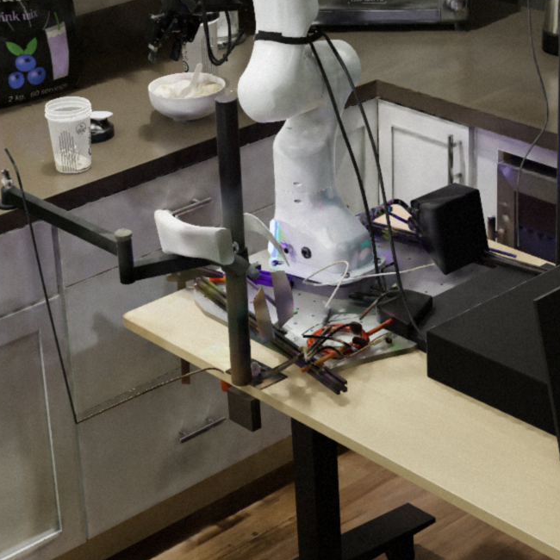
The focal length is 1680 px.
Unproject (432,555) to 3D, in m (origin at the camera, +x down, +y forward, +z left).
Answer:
(0.604, 3.710, -0.334)

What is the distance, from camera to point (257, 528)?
382.9 cm

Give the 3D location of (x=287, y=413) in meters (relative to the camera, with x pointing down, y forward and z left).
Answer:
(0.213, 2.701, -0.012)

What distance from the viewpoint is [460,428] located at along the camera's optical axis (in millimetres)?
2598

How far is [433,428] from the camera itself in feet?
8.539

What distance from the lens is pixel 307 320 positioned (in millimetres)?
2931

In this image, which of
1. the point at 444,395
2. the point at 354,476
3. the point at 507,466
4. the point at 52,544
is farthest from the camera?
the point at 354,476

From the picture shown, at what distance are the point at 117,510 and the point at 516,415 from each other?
4.161ft

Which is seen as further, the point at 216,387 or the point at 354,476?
the point at 354,476

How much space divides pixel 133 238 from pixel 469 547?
103.4cm

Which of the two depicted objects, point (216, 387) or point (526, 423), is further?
point (216, 387)

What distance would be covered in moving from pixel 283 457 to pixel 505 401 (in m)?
1.495

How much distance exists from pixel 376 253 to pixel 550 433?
0.521 metres

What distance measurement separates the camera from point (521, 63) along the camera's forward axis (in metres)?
3.809

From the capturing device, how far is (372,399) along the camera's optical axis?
269.3cm

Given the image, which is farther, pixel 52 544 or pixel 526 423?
pixel 52 544

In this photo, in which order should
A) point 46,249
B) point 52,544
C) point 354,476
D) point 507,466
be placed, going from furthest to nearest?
point 354,476 → point 52,544 → point 46,249 → point 507,466

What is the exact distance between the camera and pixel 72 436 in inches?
136.30

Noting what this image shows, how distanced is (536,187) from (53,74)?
1.081 m

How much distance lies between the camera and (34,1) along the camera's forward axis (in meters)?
3.624

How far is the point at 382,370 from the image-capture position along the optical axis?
9.105 feet

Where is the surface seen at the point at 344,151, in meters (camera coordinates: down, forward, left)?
(-0.290, 3.775, -0.145)

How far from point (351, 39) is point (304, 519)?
123.0 centimetres
